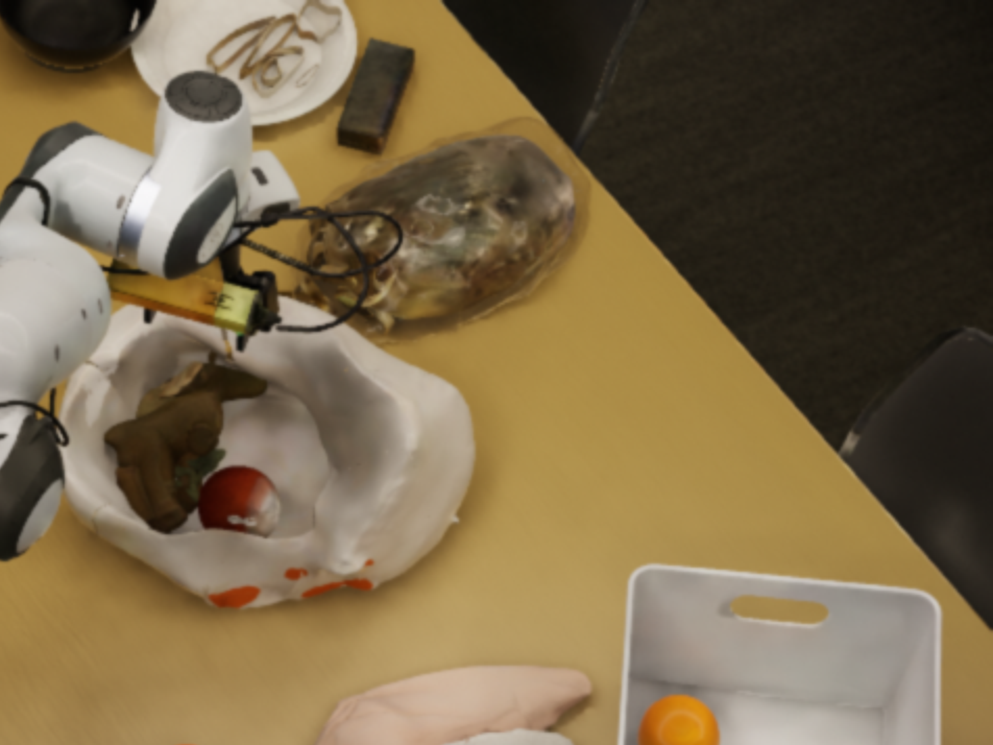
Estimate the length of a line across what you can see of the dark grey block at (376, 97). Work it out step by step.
Actual size: about 5.4 cm
Edge pixels: (350, 87), (400, 106)
Apparent size = sqrt((400 - 350)^2 + (106 - 87)^2) = 53 px
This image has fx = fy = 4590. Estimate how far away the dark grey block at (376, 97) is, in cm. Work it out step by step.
Depth = focal length * actual size / apparent size = 4590 * 5.4 / 53 = 467.7 cm
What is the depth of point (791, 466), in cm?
445.3
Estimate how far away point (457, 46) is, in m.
4.744
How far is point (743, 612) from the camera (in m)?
4.351
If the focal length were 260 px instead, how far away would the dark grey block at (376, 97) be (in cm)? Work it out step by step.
Depth = focal length * actual size / apparent size = 260 * 5.4 / 53 = 26.5 cm
